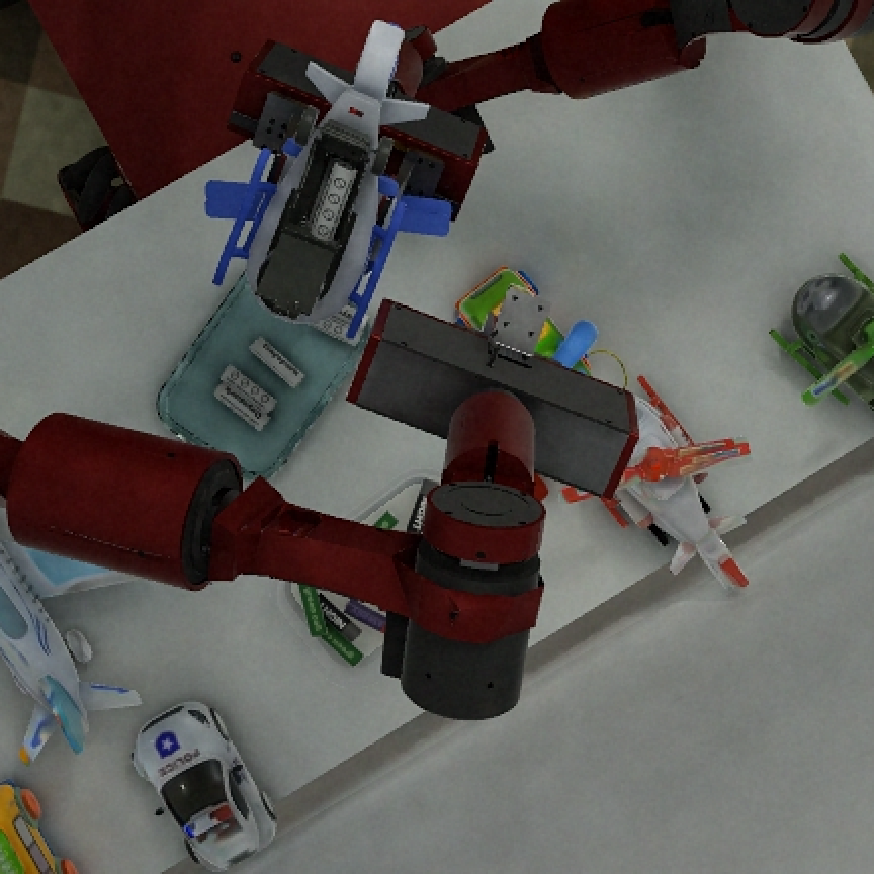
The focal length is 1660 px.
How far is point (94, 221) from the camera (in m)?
2.051
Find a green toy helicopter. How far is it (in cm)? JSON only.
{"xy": [866, 344], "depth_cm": 132.4}
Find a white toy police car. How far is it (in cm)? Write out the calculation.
Position in the image: (215, 773)
Edges: (159, 716), (243, 859)
Apparent span = √((243 − 159)² + (859 − 716)²) = 166 px
True span ≈ 13.5 cm
Distance = focal length × true span / apparent span = 1660 × 13.5 / 166 = 135.0 cm
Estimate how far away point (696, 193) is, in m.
1.410
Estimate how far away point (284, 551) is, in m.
0.805
